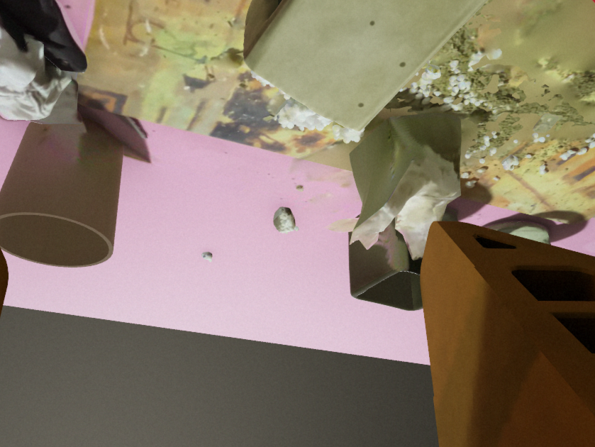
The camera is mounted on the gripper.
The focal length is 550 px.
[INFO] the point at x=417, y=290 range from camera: 52.4 centimeters
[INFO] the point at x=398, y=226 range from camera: 42.6 centimeters
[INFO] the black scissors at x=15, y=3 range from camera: 28.8 centimeters
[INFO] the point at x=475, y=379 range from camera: 7.1 centimeters
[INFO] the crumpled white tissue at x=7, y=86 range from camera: 31.5 centimeters
